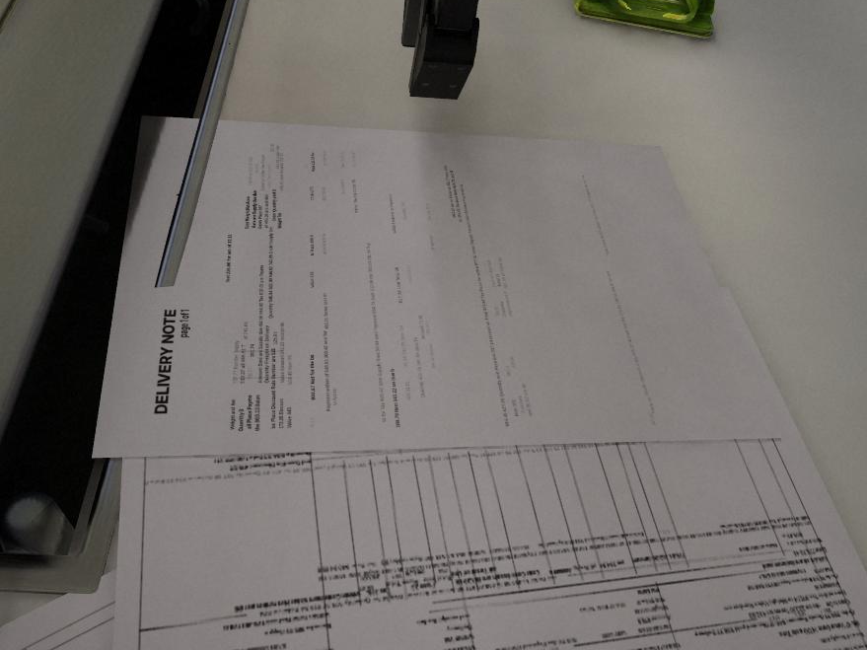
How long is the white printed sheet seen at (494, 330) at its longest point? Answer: Best guess, 296 mm.
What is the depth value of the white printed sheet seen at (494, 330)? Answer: Maybe 455 mm.
